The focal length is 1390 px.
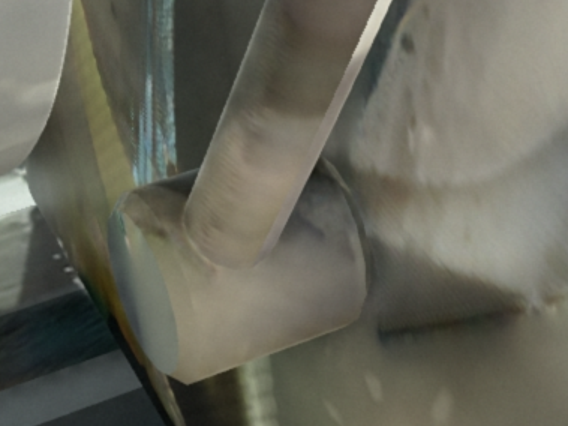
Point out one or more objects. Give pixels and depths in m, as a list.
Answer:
- grey metal lever (301, 258): 0.211 m

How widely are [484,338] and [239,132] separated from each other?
0.046 m

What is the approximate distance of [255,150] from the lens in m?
0.181

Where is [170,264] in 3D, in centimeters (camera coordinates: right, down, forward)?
(-1.7, 0.8, 20.4)

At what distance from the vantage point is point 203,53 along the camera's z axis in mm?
256

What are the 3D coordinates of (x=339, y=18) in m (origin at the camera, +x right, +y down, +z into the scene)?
(0.006, -0.022, 0.158)

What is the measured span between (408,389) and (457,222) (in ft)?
0.130

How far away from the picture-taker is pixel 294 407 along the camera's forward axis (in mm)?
268

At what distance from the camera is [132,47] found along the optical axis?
0.952 feet

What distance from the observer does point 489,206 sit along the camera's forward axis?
0.599ft

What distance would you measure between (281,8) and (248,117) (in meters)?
0.020

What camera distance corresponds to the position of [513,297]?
184 mm

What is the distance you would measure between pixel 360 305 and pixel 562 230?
0.186ft

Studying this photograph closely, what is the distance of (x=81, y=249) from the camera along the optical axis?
1.239 feet

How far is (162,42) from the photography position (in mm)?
273
